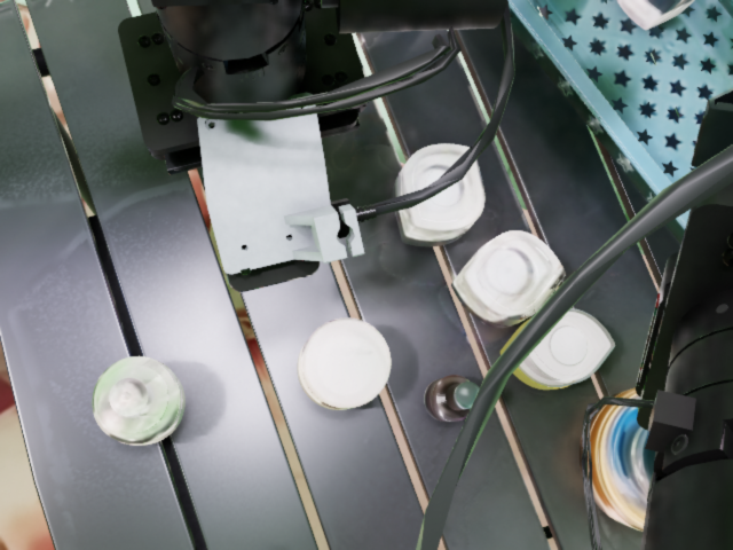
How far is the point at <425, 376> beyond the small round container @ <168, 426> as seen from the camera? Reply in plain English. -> By about 6.7 cm.
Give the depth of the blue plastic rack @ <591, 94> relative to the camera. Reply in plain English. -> The depth is 46.4 cm.
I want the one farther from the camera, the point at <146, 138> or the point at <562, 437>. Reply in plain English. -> The point at <562, 437> is further away.
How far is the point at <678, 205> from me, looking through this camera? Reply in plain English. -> Depth: 13.7 cm.
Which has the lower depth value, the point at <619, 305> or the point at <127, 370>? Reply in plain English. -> Closer: the point at <127, 370>
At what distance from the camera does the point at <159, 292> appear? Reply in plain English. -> 48.9 cm, roughly.
